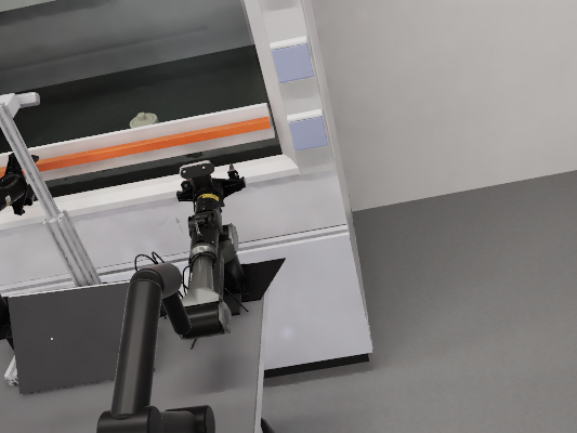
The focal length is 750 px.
measured depth of point (573,256) (metres) = 2.7
point (277,223) or point (0,392) in front = point (0,392)
estimated depth of point (288,411) (metres) = 2.4
point (201,336) depth (metres) = 1.4
